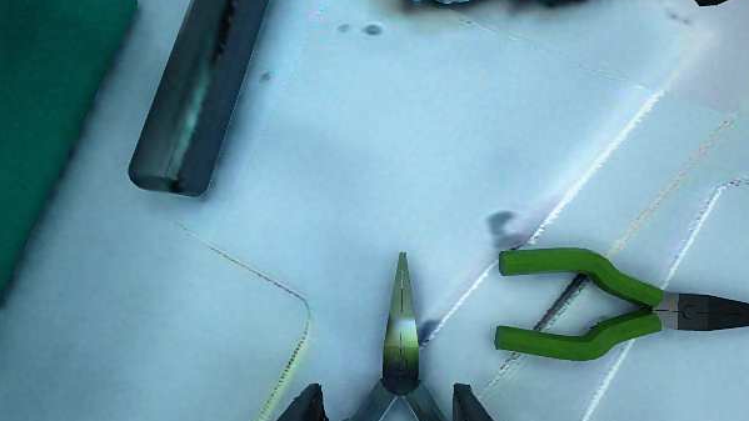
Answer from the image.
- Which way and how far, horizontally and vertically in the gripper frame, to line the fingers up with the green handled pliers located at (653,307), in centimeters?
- Right: 9 centimeters; up: 2 centimeters.
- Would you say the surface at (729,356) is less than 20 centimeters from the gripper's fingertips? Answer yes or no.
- Yes.
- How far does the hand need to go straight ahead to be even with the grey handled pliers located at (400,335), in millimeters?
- 17 millimeters.
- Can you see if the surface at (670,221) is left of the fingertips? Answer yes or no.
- No.
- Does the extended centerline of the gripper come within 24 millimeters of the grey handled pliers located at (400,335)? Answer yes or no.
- Yes.
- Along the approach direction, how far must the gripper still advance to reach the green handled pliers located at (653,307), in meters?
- 0.02 meters.
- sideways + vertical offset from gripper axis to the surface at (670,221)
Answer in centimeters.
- Right: 10 centimeters; up: 5 centimeters.
